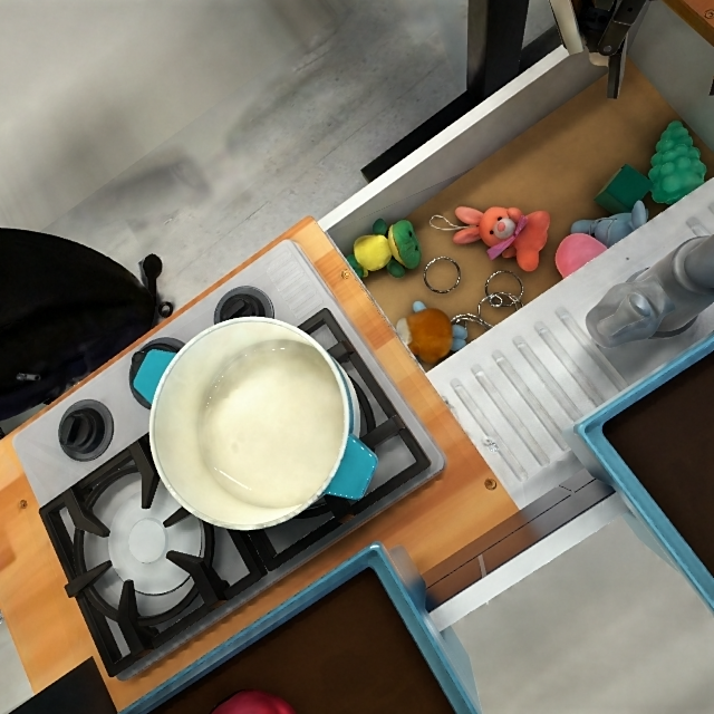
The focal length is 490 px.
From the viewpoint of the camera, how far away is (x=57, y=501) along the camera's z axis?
379 mm

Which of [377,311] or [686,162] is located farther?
[686,162]

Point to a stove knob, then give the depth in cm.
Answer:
(78, 433), 38.1 cm

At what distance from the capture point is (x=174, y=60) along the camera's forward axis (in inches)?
45.96

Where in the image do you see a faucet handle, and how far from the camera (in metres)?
(628, 306), 0.257 metres

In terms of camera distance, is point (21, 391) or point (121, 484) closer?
point (121, 484)

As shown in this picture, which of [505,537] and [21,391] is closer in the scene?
[505,537]

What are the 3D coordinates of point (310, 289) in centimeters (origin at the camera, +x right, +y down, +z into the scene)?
(-3.6, -5.2, 37.8)

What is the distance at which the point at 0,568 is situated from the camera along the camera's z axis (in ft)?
1.34

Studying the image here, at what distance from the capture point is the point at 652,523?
0.566 ft

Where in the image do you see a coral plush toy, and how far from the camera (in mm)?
(509,224), 425 mm

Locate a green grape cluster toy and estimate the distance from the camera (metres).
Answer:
(682, 165), 0.413 metres

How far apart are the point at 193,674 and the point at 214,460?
15.5cm

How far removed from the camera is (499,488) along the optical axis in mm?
342

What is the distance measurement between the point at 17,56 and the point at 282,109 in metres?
0.77

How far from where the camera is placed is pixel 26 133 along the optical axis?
1220 mm

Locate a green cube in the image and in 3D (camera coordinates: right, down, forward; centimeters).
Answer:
(623, 182), at (23.2, -15.2, 42.7)

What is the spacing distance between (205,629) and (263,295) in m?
0.26

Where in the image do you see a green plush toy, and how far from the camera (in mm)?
(373, 247), 449 mm

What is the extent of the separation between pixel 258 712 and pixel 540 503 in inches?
7.94

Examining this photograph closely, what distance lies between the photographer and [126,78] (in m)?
1.19

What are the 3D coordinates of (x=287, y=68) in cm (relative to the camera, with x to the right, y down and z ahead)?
(-15.7, -65.1, 110.4)

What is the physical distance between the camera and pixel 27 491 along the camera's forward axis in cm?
41.5
